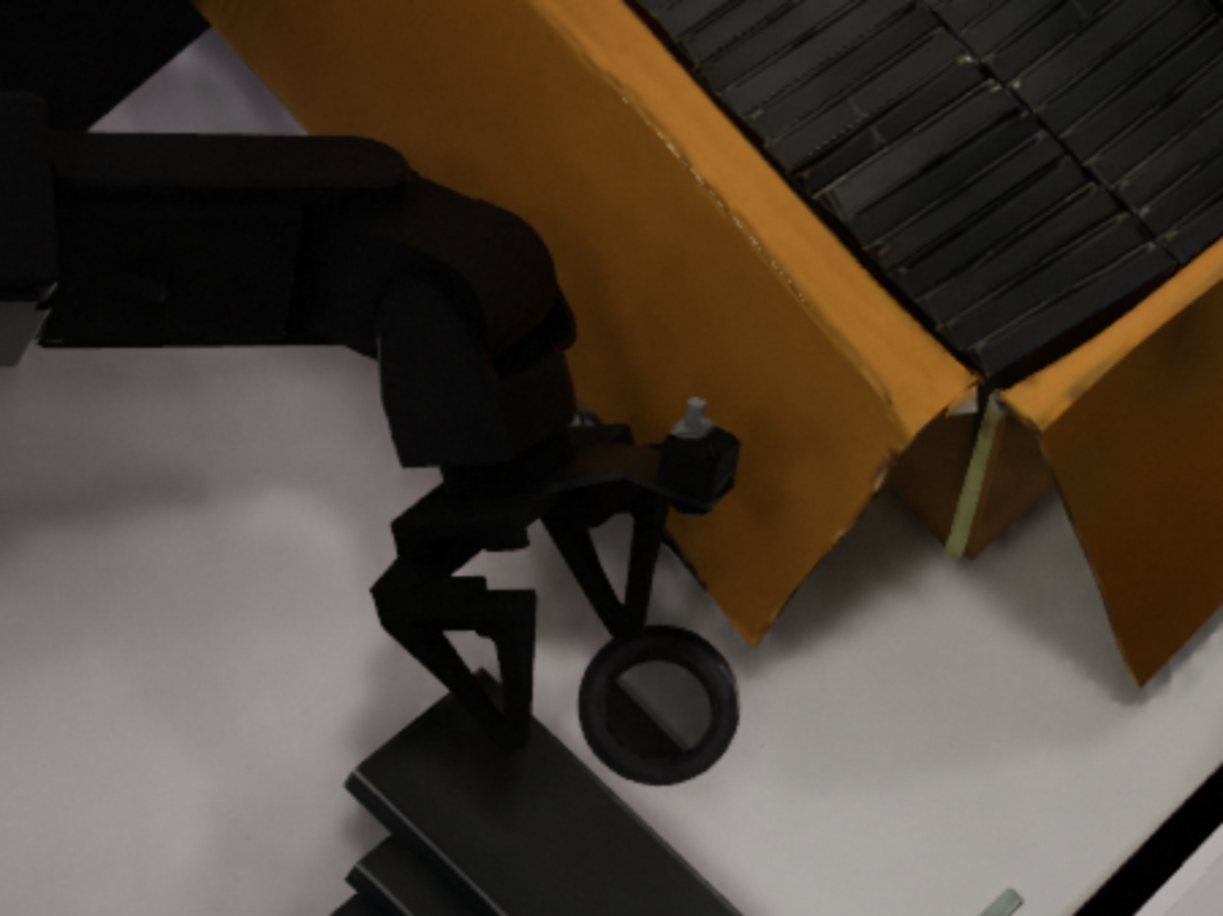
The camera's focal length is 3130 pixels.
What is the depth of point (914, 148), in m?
1.295
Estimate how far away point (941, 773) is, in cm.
141.8
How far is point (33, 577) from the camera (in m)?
1.433
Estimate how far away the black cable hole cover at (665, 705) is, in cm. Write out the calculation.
True size ≈ 7.3 cm
Edges: (578, 705), (739, 705)
Size in pixels = 739 - 578 = 161 px
Distance = focal length × true size / size in pixels = 3130 × 7.3 / 161 = 141.9 cm
